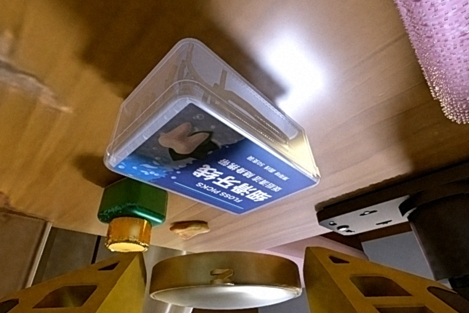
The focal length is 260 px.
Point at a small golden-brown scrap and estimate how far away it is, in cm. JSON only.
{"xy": [186, 227], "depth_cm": 26.9}
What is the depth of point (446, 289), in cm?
6.0
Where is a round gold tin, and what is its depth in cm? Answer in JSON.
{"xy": [277, 278], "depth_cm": 7.8}
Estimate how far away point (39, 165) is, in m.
0.173
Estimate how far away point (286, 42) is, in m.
0.105
